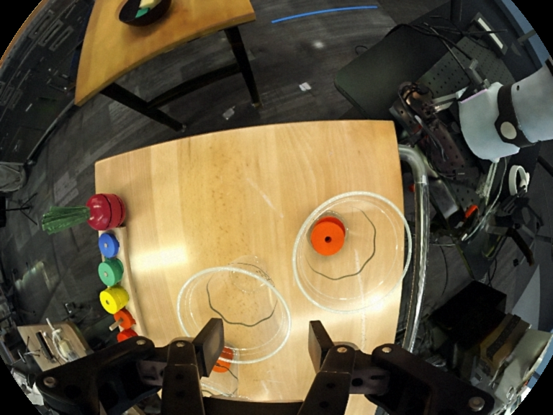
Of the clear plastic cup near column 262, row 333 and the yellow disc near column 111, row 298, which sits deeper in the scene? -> The yellow disc
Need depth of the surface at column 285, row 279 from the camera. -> 10 in
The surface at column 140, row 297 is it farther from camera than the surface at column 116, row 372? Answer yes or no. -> Yes
